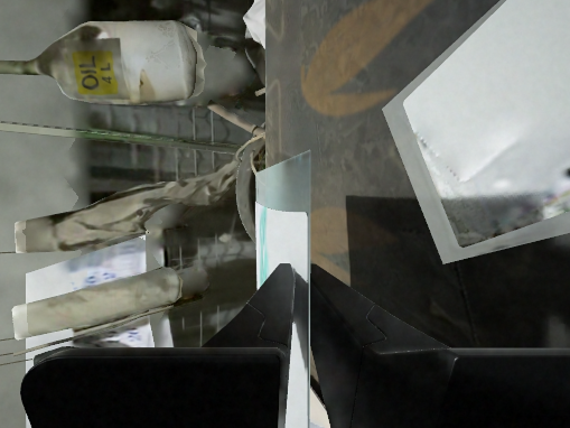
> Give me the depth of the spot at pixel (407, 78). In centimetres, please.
about 18.3 cm
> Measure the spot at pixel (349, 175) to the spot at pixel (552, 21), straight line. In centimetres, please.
about 12.9 cm
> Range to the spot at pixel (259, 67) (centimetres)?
about 97.5 cm
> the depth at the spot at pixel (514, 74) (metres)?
about 0.134 m
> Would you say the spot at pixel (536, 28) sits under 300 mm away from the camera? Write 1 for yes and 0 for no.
1
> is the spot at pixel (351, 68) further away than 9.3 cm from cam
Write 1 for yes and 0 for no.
1
